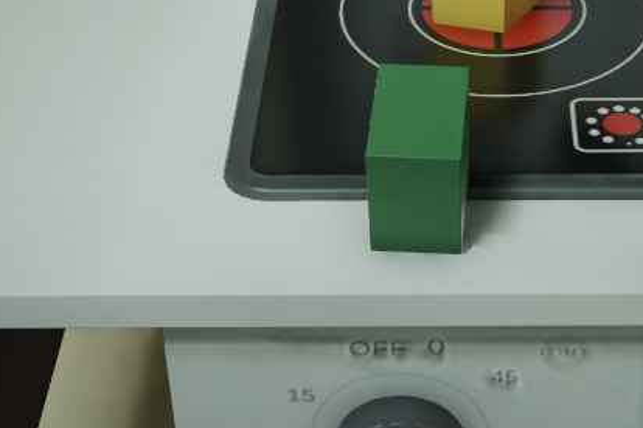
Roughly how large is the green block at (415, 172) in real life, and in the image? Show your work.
Physical size ≈ 5.3 cm
Endpoints: (413, 252), (420, 65)
Size in the image = √((420 - 413)² + (252 - 65)²) = 187 px
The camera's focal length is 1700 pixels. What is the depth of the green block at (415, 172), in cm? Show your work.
Depth = focal length · physical size / size in the image = 1700 · 5.3 / 187 = 48.2 cm
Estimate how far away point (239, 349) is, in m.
0.484
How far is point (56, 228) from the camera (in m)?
0.485
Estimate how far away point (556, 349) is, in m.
0.488
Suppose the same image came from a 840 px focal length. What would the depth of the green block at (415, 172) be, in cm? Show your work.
Depth = focal length · physical size / size in the image = 840 · 5.3 / 187 = 23.8 cm
